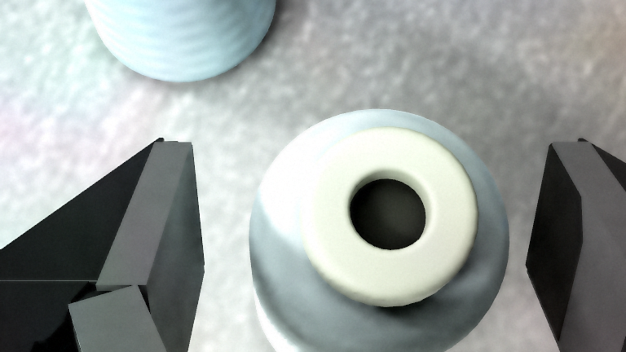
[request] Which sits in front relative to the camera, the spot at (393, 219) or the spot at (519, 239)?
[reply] Looking at the spot at (393, 219) and the spot at (519, 239), what sits nearer the lens is the spot at (393, 219).
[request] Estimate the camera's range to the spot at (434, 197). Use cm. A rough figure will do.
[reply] In camera coordinates, the spot at (434, 197) has a depth of 9 centimeters.
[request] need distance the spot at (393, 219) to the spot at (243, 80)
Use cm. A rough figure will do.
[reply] Straight-line distance, the spot at (393, 219) to the spot at (243, 80): 12 centimeters.
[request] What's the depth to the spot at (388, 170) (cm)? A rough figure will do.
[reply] The spot at (388, 170) appears at a camera distance of 9 centimeters.
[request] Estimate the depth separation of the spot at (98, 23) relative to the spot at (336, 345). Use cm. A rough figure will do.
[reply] In this image, the spot at (98, 23) is behind the spot at (336, 345) by roughly 9 centimeters.
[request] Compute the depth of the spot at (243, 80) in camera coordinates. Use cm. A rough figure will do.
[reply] The distance between the lens and the spot at (243, 80) is 21 centimeters.
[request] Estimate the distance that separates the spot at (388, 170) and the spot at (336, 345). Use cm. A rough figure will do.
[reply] Measured in 3D, the distance from the spot at (388, 170) to the spot at (336, 345) is 3 centimeters.
